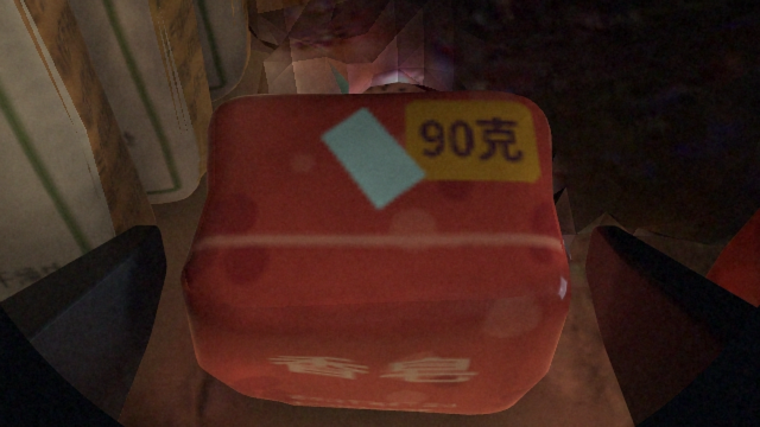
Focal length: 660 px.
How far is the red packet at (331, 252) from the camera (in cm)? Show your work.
Physical span ≈ 6.1 cm
Edges: (187, 252), (564, 252)
Span in the image = 564 − 187 = 377 px
Depth = focal length × physical span ÷ span in the image = 660 × 6.1 ÷ 377 = 10.7 cm
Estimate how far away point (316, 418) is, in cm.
15.0
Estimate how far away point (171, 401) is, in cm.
15.2
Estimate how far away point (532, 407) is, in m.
0.152
